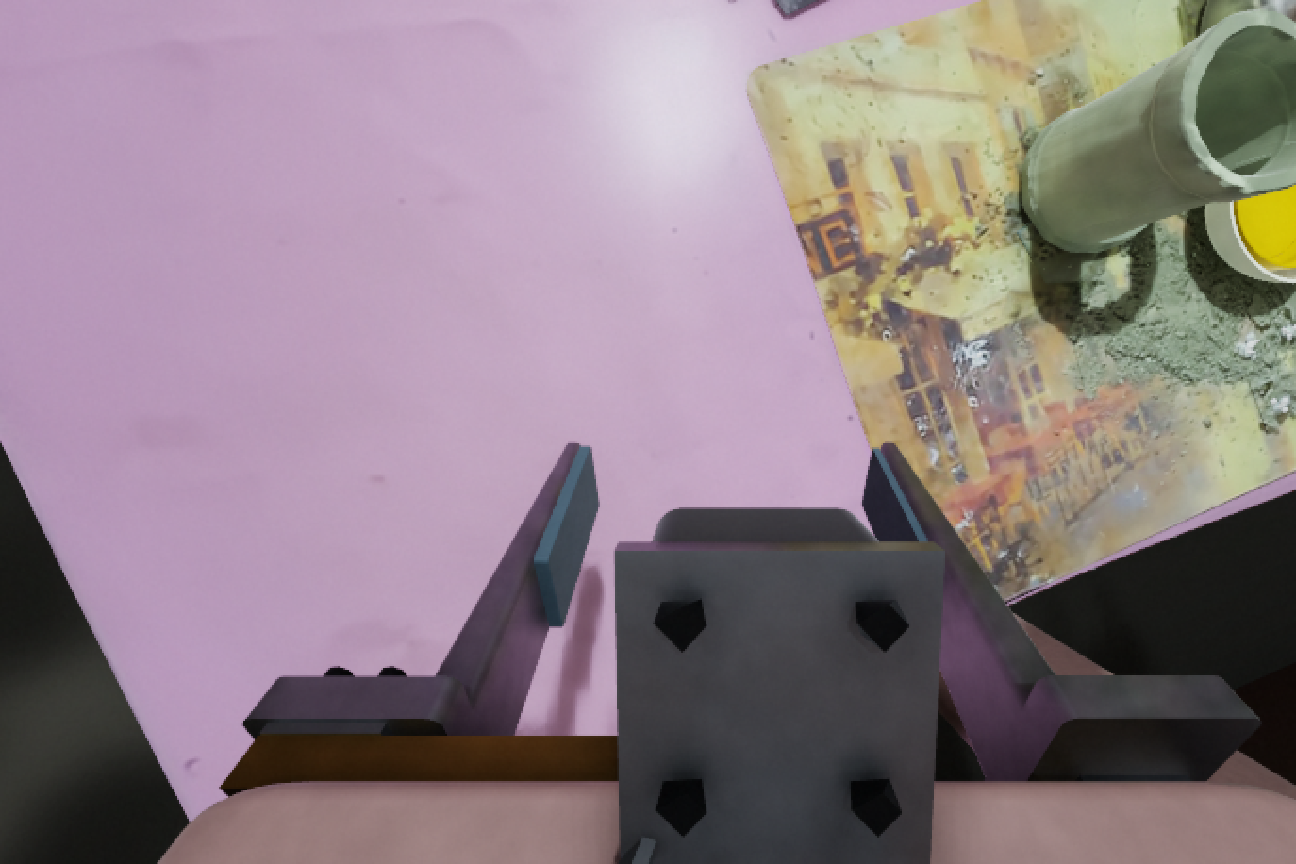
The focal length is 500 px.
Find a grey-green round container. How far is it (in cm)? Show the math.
Pixel: (1238, 117)
Edges: (1140, 73), (1217, 201)
Size in pixels = √((1217 - 1140)² + (201 - 73)²) = 149 px
True size ≈ 6.3 cm
Depth = focal length × true size / size in pixels = 500 × 6.3 / 149 = 21.1 cm
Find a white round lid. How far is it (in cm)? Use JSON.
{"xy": [1232, 242], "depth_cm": 25.1}
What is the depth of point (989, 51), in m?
0.254
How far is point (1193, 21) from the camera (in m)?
0.269
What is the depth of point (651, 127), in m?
0.235
